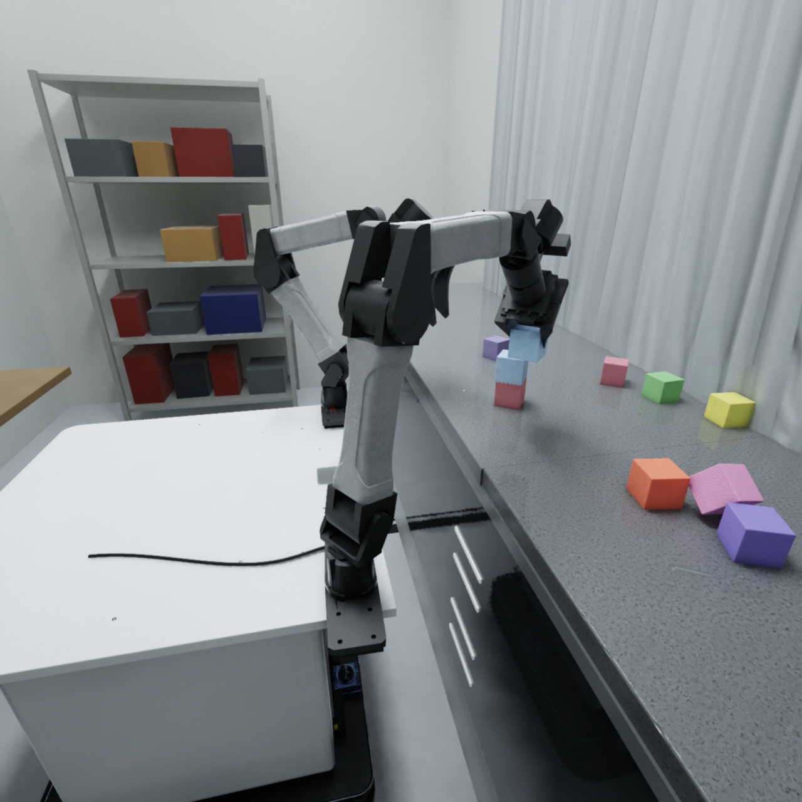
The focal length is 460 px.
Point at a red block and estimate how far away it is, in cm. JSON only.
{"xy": [509, 395], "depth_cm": 96.3}
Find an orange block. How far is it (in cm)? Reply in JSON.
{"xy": [659, 480], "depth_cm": 63.7}
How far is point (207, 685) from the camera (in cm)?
78.6
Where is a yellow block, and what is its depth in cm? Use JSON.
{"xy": [720, 413], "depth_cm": 89.2}
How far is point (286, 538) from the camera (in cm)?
73.6
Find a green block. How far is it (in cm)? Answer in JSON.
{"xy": [661, 390], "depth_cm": 98.3}
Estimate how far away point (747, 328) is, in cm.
88.4
